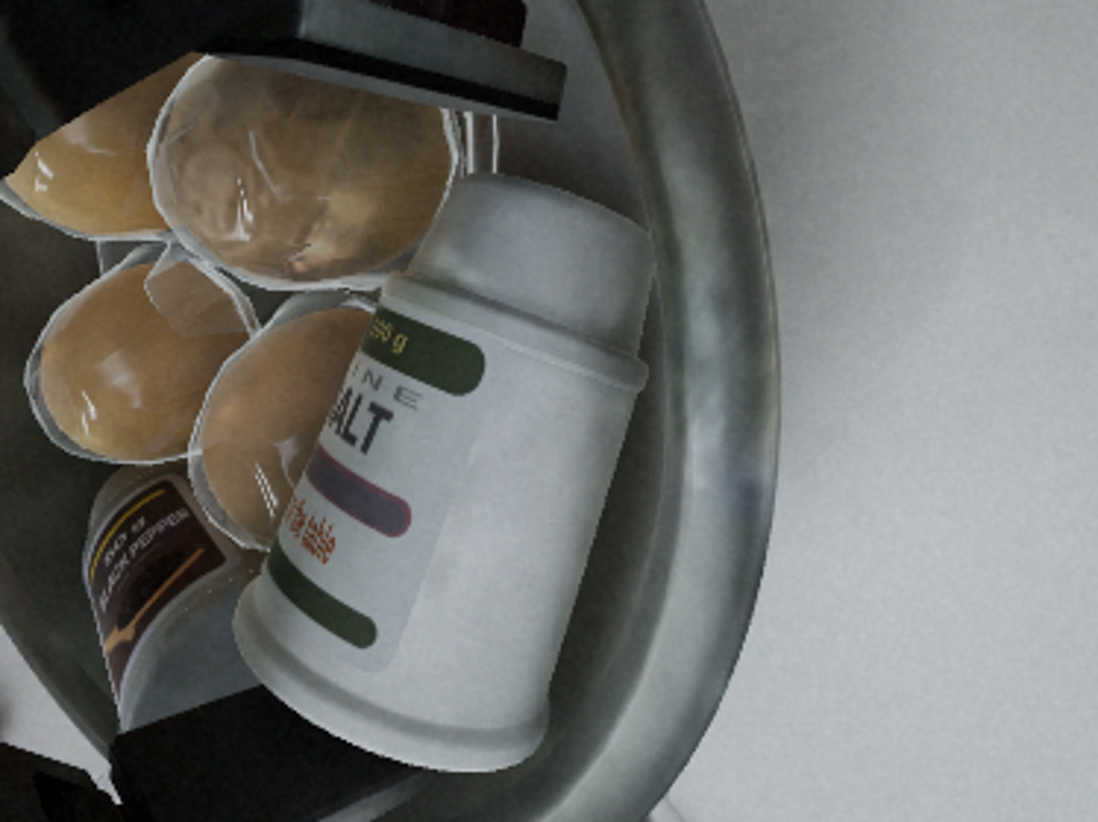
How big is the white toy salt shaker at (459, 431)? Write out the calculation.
True span ≈ 6.7 cm
Edge pixels: (367, 751), (531, 182)
Span in pixels = sqrt((531 - 367)^2 + (751 - 182)^2) = 592 px
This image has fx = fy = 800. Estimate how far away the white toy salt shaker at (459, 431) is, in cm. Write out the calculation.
Depth = focal length * true span / span in pixels = 800 * 6.7 / 592 = 9.1 cm
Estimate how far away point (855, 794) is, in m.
0.15
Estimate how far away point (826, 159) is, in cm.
13.3
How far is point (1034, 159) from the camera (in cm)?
11.7
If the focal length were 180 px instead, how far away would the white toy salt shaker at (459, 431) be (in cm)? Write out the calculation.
Depth = focal length * true span / span in pixels = 180 * 6.7 / 592 = 2.0 cm
